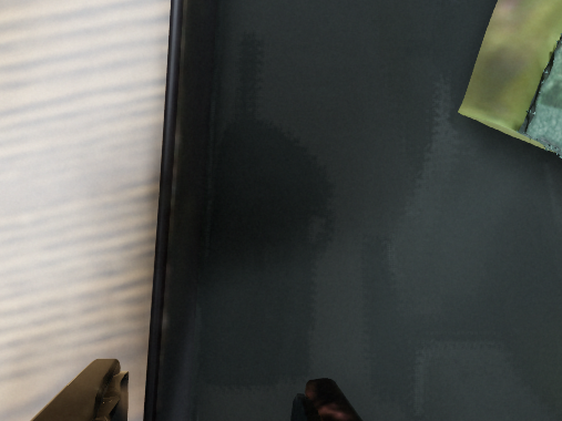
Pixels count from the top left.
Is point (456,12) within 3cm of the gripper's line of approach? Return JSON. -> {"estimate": false}
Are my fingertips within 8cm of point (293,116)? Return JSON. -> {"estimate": true}
